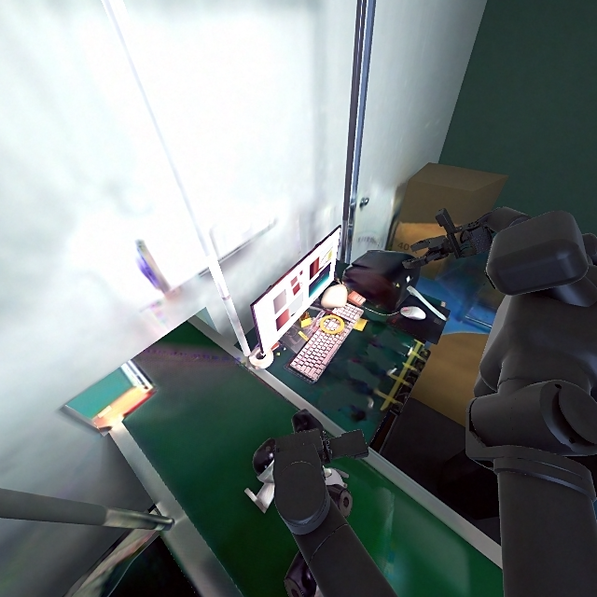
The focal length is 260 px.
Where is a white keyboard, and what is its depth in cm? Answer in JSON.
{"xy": [325, 345], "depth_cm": 106.9}
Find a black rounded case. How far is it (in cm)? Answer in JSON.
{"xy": [380, 285], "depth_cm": 114.6}
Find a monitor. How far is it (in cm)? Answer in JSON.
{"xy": [307, 286], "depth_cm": 105.6}
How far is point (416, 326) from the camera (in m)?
1.14
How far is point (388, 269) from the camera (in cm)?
115.3
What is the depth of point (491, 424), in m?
0.37
